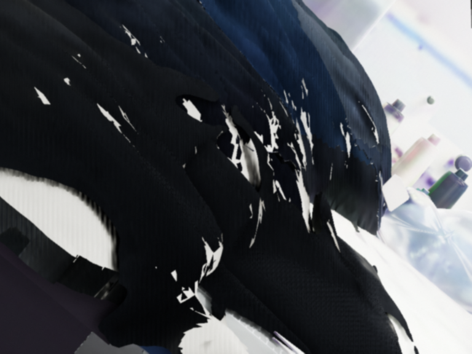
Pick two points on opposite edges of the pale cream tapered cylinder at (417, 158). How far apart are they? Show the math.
Real size ≈ 3.3 cm
Edge pixels: (407, 150), (428, 167)
Apparent size = √((428 - 407)² + (167 - 150)²) = 27 px
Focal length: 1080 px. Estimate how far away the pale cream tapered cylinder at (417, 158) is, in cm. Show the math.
Depth = focal length × real size / apparent size = 1080 × 3.3 / 27 = 132.0 cm
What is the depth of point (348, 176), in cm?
106.6
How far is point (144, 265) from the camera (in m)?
0.557
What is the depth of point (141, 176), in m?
0.594
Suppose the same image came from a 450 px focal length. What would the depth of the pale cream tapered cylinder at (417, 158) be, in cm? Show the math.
Depth = focal length × real size / apparent size = 450 × 3.3 / 27 = 55.0 cm
